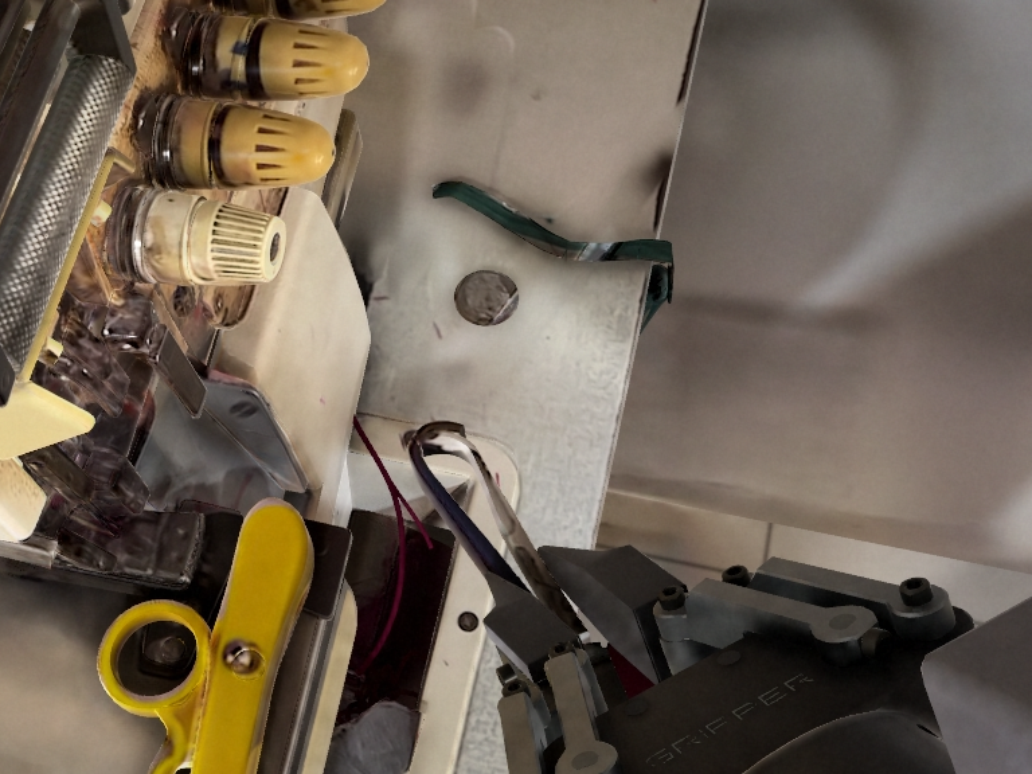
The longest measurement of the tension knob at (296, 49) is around 40 millimetres.
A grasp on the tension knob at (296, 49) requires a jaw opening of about 19 millimetres.
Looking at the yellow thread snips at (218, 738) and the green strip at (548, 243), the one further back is the green strip.
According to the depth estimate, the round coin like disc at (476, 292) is 515 millimetres from the camera.
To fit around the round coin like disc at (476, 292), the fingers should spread 22 millimetres.
